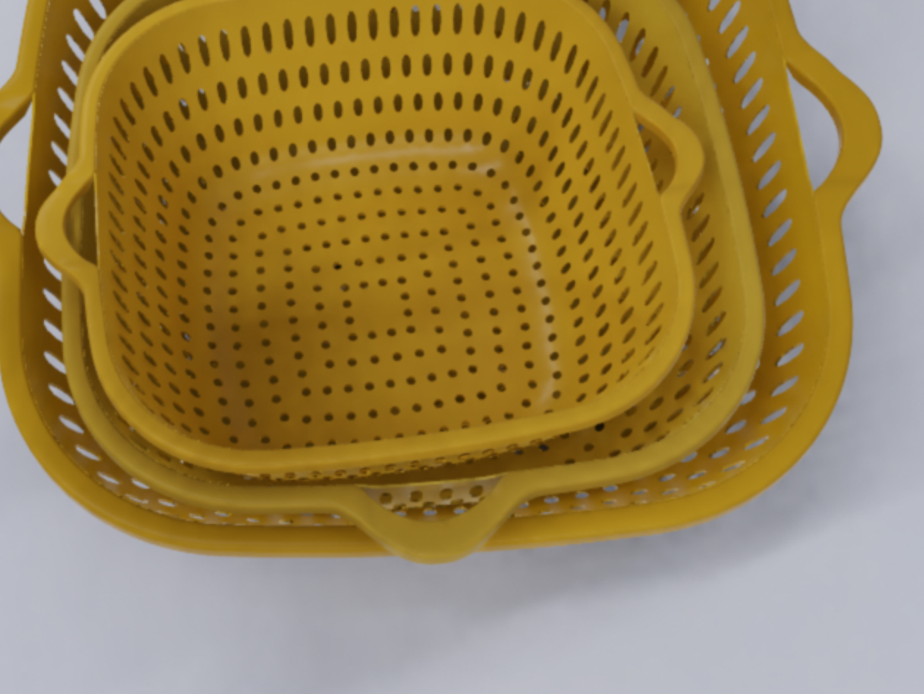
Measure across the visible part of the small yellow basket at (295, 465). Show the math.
True size ≈ 15.3 cm
Opposite edges: (51, 265), (700, 178)
Apparent size = √((700 - 51)² + (265 - 178)²) = 655 px
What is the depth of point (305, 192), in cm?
39.5
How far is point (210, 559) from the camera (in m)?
0.36
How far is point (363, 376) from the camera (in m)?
0.36
